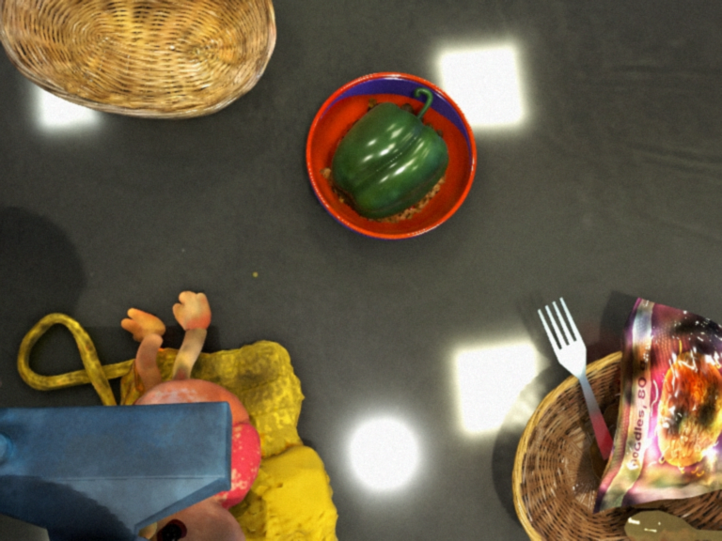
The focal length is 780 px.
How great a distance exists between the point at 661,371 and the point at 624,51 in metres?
0.30

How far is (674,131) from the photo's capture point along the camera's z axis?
2.300 ft

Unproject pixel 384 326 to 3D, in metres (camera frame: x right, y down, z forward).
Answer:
(0.020, 0.048, 0.668)

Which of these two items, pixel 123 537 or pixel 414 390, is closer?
pixel 123 537

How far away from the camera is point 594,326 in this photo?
0.68 metres

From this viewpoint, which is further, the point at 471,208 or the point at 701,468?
the point at 471,208

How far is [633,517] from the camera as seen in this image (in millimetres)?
623

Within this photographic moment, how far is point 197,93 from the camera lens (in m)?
0.68

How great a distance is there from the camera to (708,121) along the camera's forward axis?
704 millimetres

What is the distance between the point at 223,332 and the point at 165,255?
0.08 meters

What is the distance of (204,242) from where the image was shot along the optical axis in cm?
67.0

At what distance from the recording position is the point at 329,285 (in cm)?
67.0

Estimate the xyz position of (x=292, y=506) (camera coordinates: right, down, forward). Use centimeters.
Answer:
(-5.1, 17.6, 58.2)

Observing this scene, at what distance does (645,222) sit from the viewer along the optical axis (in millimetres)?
690

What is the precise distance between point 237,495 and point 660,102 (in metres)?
0.50

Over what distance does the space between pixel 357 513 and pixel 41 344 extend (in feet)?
0.98

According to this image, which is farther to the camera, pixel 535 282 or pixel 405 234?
pixel 535 282
